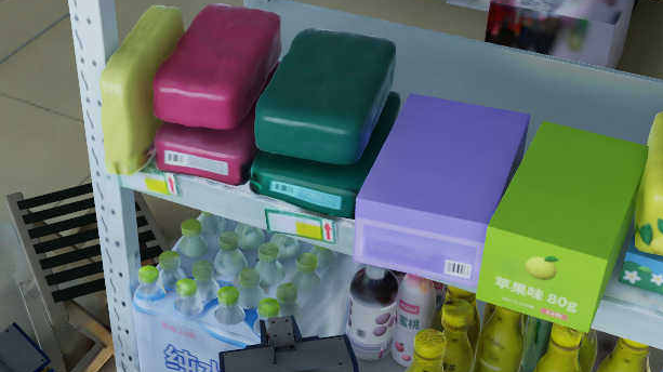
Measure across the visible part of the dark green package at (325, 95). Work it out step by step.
Physical size ≈ 15.1 cm
Endpoints: (268, 85), (383, 105)
Size in pixels = √((383 − 268)² + (105 − 85)²) = 117 px
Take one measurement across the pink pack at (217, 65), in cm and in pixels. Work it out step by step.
Physical size ≈ 12.7 cm
Endpoints: (177, 42), (261, 90)
Size in pixels = √((261 − 177)² + (90 − 42)²) = 97 px
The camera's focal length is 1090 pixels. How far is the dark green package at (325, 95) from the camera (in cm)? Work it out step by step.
Distance = focal length × physical size ÷ size in pixels = 1090 × 15.1 ÷ 117 = 140.7 cm
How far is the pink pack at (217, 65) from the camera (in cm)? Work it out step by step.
Distance = focal length × physical size ÷ size in pixels = 1090 × 12.7 ÷ 97 = 142.7 cm
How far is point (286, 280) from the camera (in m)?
1.628
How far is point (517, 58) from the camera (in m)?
1.633
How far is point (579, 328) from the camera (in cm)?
119.8
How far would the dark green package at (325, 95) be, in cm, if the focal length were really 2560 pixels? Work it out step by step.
Distance = focal length × physical size ÷ size in pixels = 2560 × 15.1 ÷ 117 = 330.4 cm
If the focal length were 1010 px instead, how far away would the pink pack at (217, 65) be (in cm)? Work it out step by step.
Distance = focal length × physical size ÷ size in pixels = 1010 × 12.7 ÷ 97 = 132.2 cm
